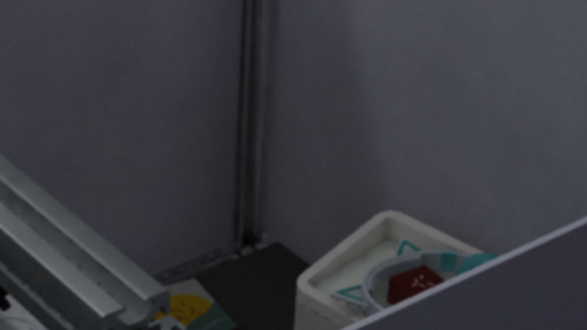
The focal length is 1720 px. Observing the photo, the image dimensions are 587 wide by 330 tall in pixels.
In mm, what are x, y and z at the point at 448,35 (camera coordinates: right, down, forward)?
(202, -168, 2256)

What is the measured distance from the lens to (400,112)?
238.4cm

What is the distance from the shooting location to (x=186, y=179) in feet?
8.635

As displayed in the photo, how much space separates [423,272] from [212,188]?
597 millimetres

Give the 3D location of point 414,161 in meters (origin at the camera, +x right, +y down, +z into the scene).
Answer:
(0.166, -0.004, 2.392)

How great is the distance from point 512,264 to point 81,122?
1.492 meters

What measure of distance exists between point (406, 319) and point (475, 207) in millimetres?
1348

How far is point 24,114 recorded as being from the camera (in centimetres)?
237.7

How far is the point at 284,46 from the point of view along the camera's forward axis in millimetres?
2553

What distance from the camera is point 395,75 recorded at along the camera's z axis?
236.8 centimetres

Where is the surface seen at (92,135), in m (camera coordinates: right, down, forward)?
(-0.290, -0.043, 2.472)

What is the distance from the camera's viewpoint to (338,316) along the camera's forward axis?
213.2 centimetres

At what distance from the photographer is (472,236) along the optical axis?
2340 mm

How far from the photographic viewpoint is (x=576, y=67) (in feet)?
6.857

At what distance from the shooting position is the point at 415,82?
2.338 metres
